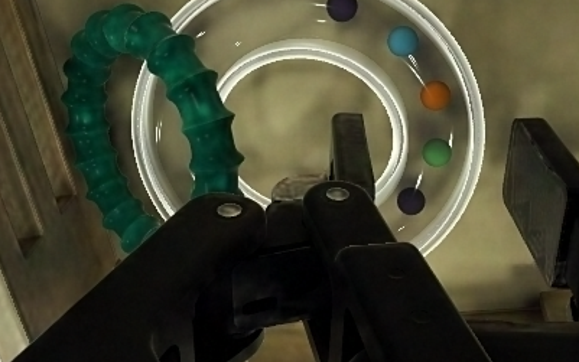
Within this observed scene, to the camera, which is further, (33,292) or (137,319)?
(33,292)

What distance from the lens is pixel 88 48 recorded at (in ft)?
0.548

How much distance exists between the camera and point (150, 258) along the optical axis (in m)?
0.107

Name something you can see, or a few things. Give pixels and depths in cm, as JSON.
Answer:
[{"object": "clear ring", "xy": [373, 20], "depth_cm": 15.0}, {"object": "dark green ring", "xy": [212, 130], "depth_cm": 14.5}]

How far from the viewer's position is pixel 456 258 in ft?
0.655

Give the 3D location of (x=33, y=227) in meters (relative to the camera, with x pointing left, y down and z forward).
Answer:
(0.061, 0.011, 0.173)

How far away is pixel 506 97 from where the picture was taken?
0.580 feet

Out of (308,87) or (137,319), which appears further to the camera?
(308,87)

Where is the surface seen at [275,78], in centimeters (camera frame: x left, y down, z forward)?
(0.4, -2.6, 18.2)

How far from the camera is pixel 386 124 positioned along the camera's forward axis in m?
0.184

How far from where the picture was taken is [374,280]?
95 mm

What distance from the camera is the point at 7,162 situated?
0.166 metres

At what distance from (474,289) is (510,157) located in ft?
0.163

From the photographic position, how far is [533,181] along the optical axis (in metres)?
0.151

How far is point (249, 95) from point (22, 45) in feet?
0.185

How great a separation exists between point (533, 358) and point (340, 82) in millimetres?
100

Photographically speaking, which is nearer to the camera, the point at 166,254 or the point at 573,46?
the point at 166,254

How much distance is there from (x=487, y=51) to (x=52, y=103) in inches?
4.26
